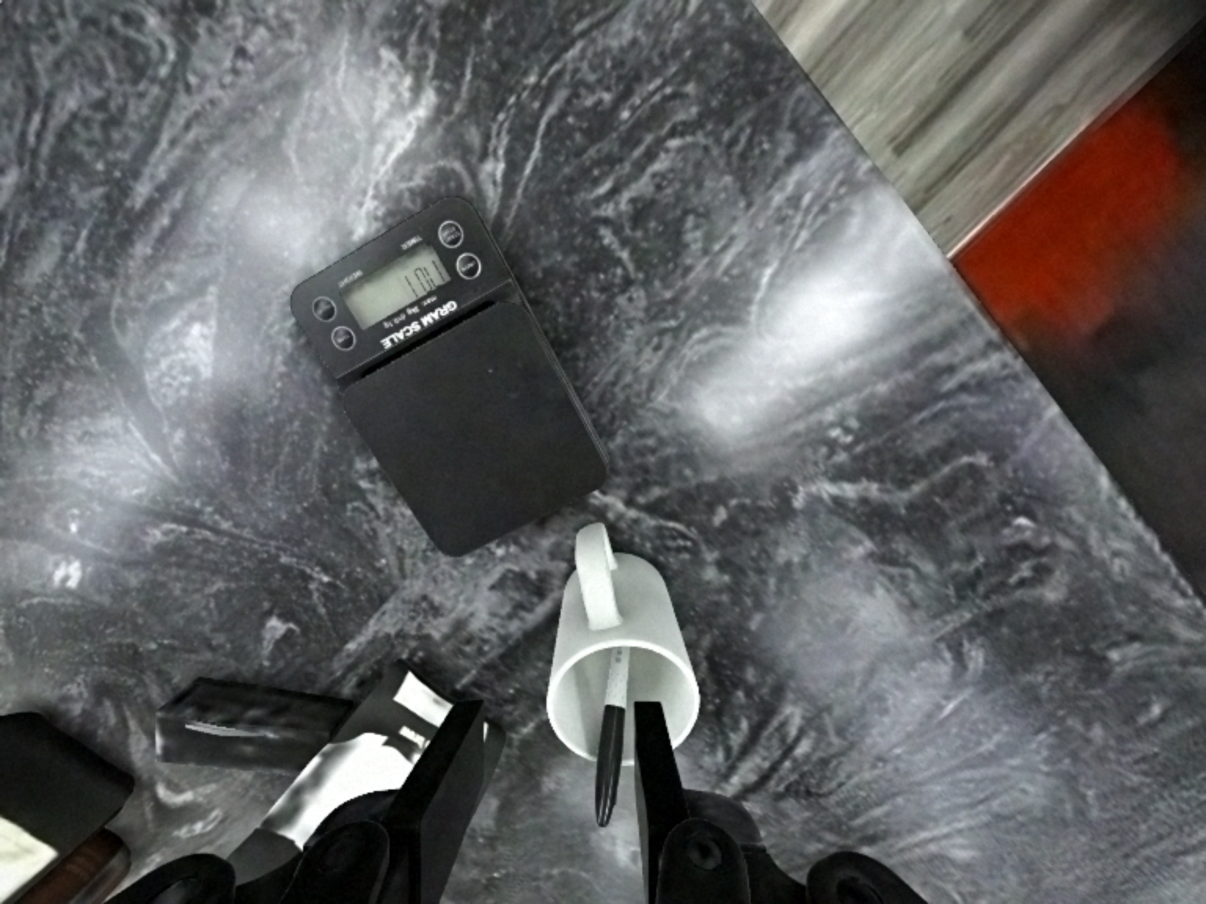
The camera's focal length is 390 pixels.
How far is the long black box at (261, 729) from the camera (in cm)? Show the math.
True size ≈ 12.3 cm
Edges: (155, 716), (329, 738)
Apparent size = √((329 - 155)² + (738 - 716)²) = 175 px
Depth = focal length × true size / apparent size = 390 × 12.3 / 175 = 27.4 cm
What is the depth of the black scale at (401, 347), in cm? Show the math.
True size ≈ 19.4 cm
Edges: (373, 239), (525, 525)
Apparent size = √((525 - 373)² + (525 - 239)²) = 324 px
Depth = focal length × true size / apparent size = 390 × 19.4 / 324 = 23.4 cm
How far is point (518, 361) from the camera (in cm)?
23.1
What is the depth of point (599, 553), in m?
0.216
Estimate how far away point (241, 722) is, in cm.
28.7
